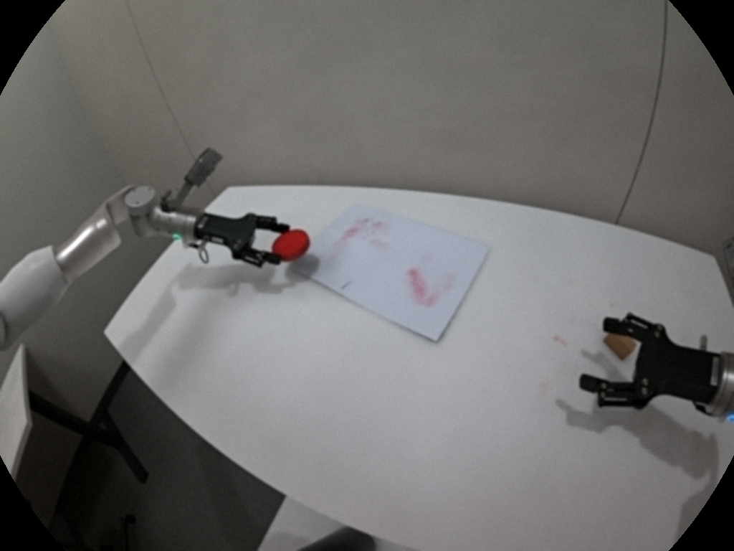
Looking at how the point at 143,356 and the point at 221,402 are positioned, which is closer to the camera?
the point at 221,402

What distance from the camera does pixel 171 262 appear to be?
1.991 feet

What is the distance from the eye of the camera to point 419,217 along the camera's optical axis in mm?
524

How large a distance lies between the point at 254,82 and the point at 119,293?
151.8cm

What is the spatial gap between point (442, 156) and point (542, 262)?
0.912 ft

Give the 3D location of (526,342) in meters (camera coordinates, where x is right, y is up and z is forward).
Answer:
(0.212, -0.089, 0.325)

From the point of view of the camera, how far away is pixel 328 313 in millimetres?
418

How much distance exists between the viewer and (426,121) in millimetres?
463

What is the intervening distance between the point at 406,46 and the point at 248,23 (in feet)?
1.122

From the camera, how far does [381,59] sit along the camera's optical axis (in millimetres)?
394

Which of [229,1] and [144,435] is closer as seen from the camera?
[229,1]

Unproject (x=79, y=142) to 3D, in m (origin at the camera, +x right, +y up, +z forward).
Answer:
(-1.488, 0.687, 0.782)

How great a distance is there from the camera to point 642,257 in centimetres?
35.3

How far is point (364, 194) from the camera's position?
1.995 ft

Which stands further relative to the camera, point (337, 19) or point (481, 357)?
point (337, 19)

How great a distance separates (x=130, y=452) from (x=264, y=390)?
148.6 centimetres

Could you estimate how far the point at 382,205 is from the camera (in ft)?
1.868
